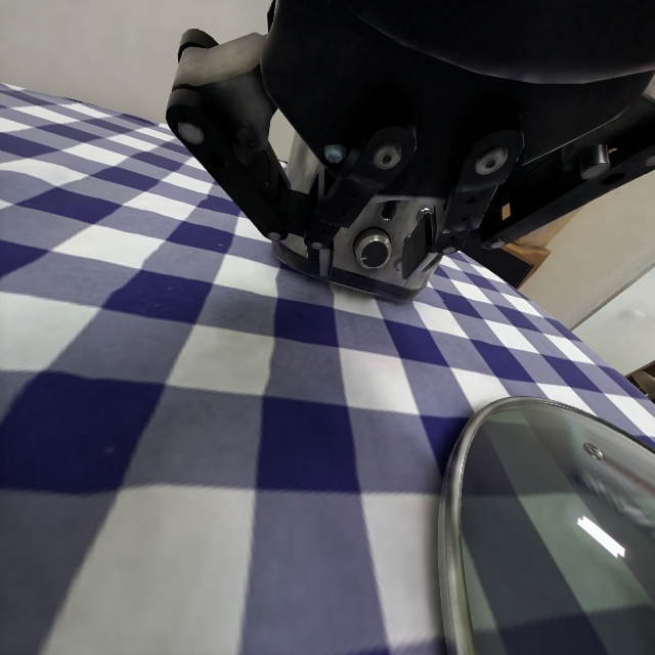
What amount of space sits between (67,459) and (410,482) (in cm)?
12.9

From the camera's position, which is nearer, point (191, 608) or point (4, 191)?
point (191, 608)

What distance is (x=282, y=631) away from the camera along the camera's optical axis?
71mm

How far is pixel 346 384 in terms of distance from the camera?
143 mm

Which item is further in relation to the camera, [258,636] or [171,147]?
[171,147]

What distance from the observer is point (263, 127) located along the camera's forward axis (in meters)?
0.068

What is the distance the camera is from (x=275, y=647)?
0.068 m

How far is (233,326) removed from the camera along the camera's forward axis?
14.7 centimetres

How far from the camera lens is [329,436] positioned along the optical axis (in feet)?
0.384

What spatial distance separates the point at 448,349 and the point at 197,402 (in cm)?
18.1

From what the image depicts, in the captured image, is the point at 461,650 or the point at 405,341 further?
the point at 405,341

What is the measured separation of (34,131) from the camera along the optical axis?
25.2cm

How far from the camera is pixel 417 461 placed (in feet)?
0.401

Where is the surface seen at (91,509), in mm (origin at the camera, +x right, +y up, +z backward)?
(-71, -55, -76)

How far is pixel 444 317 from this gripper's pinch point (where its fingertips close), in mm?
120

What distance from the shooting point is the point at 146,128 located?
0.382 metres

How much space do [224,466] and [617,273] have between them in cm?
114.0

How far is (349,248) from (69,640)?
0.202 metres

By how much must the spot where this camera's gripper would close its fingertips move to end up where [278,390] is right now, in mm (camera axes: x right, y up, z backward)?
(-49, -72, 38)

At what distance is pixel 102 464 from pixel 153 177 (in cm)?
28.9

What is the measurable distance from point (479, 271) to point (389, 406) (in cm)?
34.7

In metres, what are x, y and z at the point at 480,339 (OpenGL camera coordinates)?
(0.141, -0.011, -0.233)

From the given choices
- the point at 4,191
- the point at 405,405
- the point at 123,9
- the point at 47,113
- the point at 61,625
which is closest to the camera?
the point at 61,625

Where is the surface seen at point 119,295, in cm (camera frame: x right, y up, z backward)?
(-11.3, 1.7, -13.7)

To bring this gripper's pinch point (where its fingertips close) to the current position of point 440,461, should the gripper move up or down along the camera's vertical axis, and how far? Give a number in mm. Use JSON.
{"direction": "down", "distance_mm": 107}

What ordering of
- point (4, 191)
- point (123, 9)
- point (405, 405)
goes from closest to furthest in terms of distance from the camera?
point (405, 405) → point (4, 191) → point (123, 9)

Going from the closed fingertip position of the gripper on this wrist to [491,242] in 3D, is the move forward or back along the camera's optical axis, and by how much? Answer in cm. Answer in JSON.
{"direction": "back", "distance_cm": 5.4}
